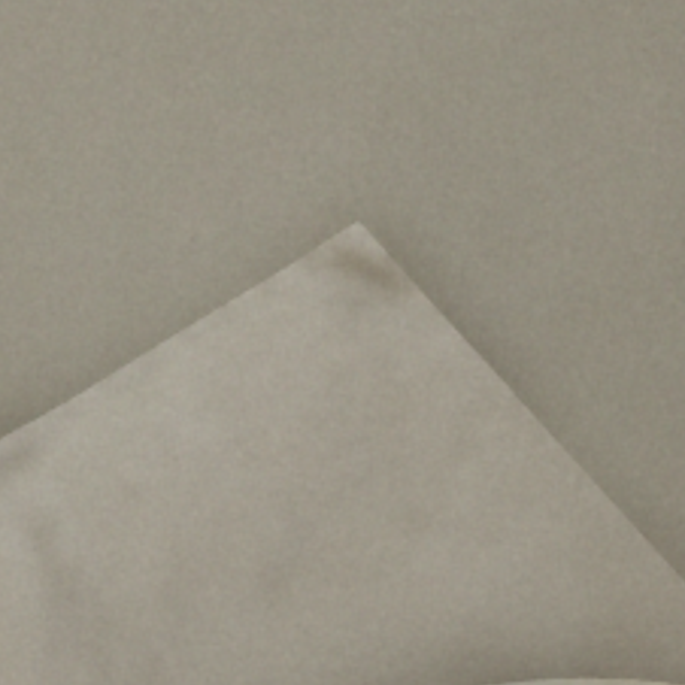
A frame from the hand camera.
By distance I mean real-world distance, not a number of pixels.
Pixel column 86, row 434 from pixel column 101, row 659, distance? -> It's about 3cm.
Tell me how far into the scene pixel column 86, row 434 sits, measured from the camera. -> I'd say 26cm.
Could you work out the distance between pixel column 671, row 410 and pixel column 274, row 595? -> I get 6cm.
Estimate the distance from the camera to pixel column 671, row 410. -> Estimated at 26cm.
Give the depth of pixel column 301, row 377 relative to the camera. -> 26cm or so.
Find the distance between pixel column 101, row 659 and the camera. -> I'd estimate 25cm.
